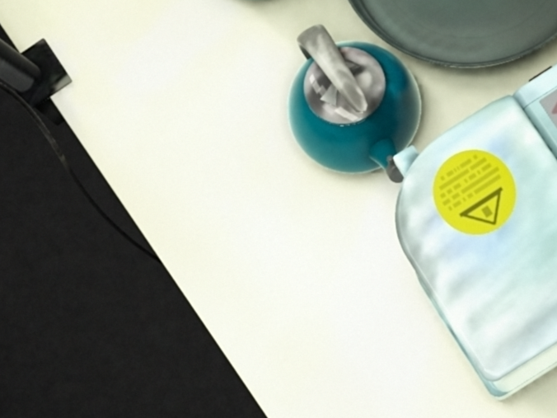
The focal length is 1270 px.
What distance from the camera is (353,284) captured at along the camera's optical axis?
113.3 centimetres

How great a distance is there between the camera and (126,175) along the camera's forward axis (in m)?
1.198

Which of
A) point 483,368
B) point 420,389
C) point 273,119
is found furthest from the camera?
point 273,119

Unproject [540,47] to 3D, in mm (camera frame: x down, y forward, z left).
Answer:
(-143, 1113, -231)

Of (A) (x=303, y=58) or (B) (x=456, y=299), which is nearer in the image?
(B) (x=456, y=299)

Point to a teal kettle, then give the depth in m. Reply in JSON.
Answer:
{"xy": [344, 147], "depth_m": 1.108}

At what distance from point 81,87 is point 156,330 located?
80.3cm

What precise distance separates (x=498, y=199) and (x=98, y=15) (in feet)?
1.641

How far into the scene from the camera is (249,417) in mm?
1913

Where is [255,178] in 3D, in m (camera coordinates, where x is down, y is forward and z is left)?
(-0.028, 1.173, 0.021)

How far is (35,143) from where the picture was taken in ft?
6.833

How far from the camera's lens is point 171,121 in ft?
3.944

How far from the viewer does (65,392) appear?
1.976 metres

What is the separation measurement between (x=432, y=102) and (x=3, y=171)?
109.3 centimetres

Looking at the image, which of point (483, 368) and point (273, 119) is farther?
point (273, 119)

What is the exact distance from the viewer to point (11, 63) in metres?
1.173

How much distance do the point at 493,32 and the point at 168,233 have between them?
35.1 centimetres

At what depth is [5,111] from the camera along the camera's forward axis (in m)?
2.106
